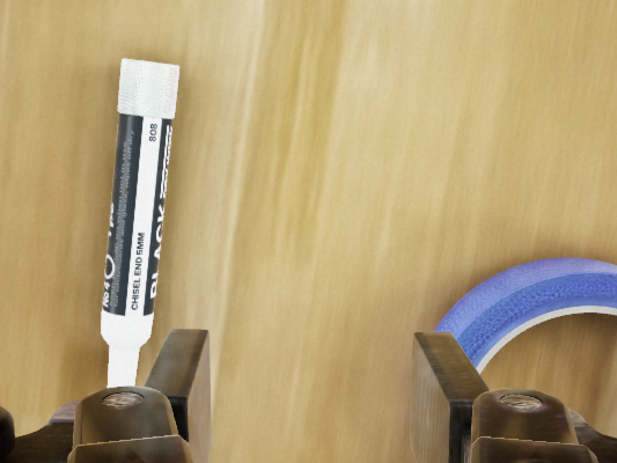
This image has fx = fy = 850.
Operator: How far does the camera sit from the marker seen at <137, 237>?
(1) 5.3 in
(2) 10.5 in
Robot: 2
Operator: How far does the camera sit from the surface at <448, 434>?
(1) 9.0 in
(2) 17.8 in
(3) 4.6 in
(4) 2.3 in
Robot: 3
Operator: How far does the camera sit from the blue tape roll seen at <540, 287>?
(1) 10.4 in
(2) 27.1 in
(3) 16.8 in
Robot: 1
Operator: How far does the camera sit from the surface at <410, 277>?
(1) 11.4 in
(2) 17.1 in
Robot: 1
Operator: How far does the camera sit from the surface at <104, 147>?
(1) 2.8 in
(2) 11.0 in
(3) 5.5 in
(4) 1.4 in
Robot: 2
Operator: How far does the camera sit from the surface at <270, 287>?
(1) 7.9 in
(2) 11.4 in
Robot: 2
